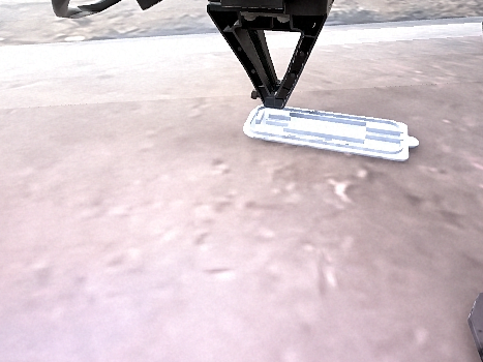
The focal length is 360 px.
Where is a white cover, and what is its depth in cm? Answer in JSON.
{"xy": [275, 129], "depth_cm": 26.3}
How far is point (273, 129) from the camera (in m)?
0.263
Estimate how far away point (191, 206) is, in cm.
21.4
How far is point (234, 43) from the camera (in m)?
0.227
